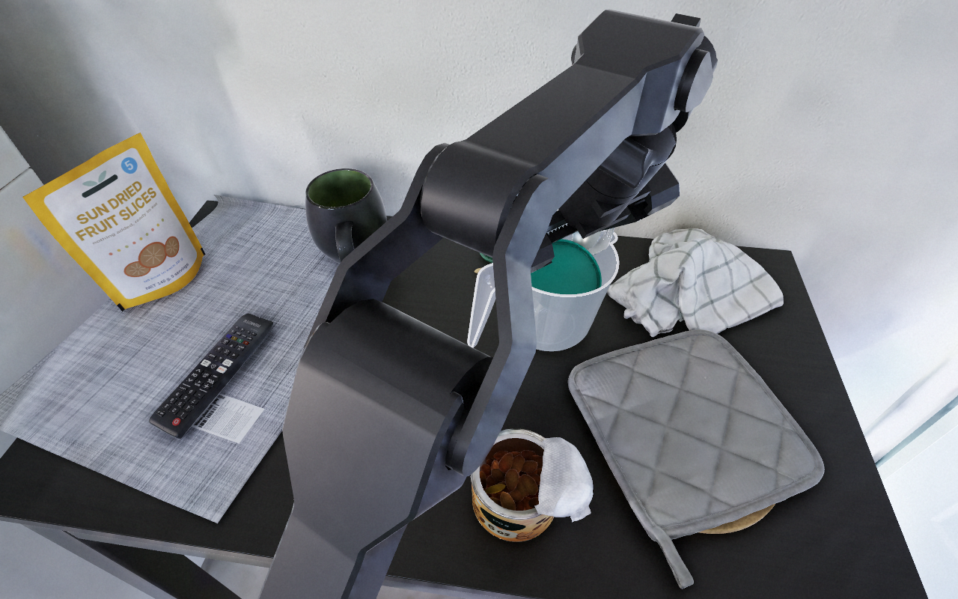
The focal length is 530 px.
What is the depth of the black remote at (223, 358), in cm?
57.9
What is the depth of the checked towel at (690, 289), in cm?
71.5
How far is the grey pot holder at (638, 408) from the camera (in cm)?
54.6
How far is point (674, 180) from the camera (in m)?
0.490
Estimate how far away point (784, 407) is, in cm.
56.6
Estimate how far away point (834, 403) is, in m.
0.591
